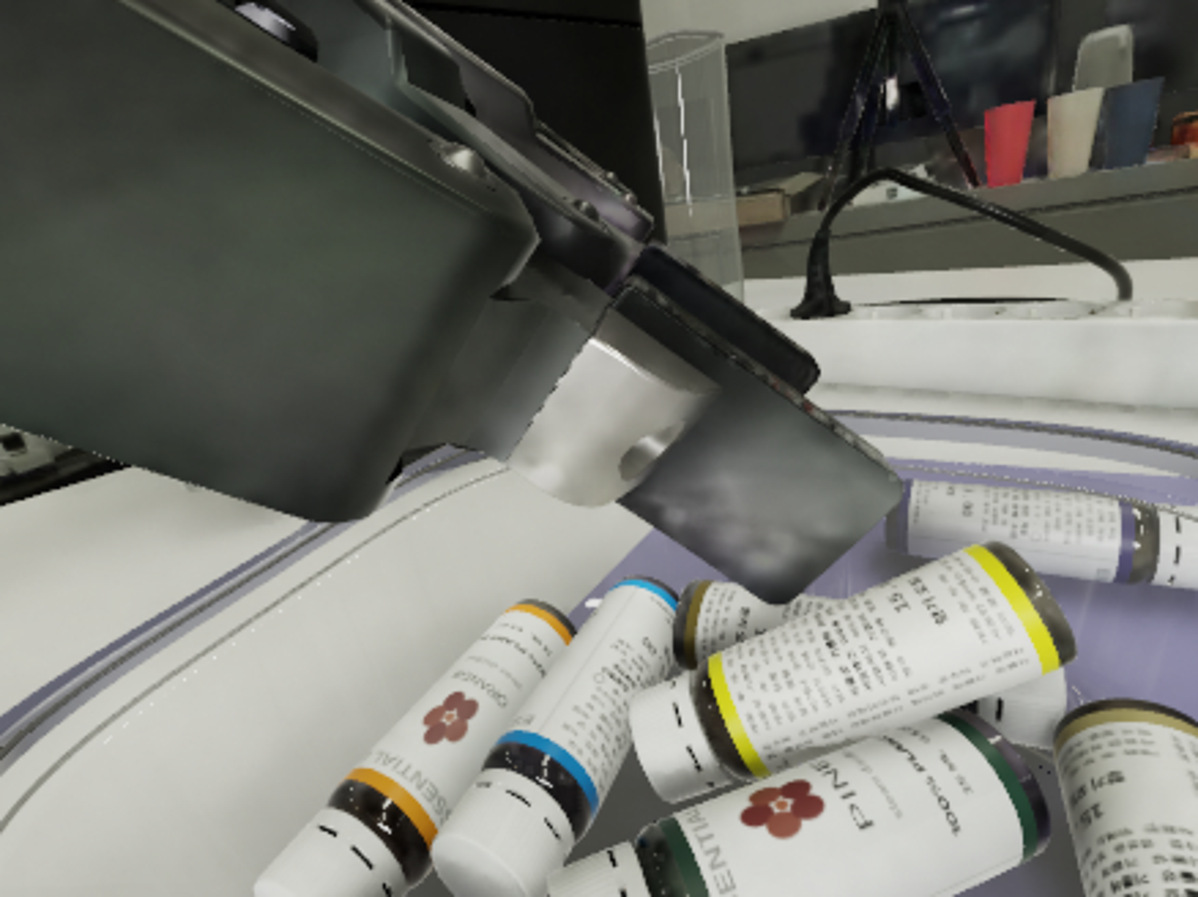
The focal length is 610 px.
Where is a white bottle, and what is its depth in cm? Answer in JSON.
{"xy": [761, 731], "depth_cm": 10.9}
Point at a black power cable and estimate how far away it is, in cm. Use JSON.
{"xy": [1109, 266], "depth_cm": 28.9}
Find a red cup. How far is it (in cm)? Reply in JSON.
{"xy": [1010, 124], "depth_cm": 117.3}
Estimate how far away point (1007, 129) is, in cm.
117.9
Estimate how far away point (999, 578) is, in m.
0.103
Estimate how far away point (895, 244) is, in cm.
129.8
